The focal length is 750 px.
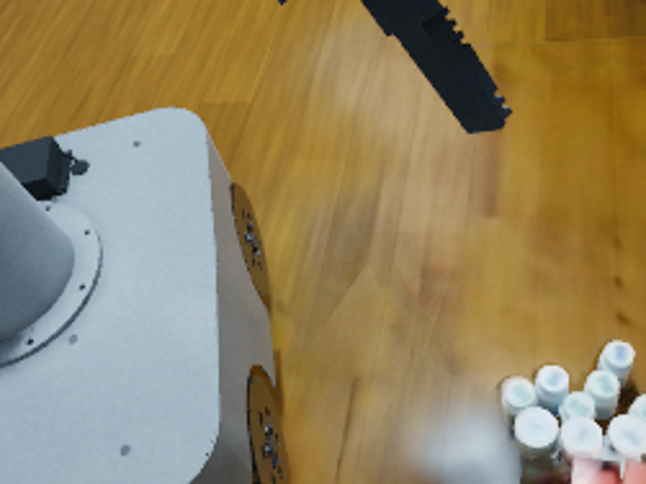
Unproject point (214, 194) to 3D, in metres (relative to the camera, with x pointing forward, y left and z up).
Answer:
(1.023, 0.149, 0.068)

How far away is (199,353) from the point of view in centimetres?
86.2

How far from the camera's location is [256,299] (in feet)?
3.666

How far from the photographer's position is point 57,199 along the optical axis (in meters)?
1.058

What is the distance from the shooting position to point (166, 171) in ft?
3.418

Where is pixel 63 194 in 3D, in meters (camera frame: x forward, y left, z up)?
(1.061, 0.369, 0.070)

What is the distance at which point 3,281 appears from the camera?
2.844 ft

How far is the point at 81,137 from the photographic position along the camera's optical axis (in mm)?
1123

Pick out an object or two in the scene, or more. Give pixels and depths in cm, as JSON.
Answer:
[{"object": "small white capped bottle", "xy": [618, 438], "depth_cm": 92.9}]

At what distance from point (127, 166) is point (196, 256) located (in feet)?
0.699

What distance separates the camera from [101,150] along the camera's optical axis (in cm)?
109.6

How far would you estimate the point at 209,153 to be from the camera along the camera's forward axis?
1.059m
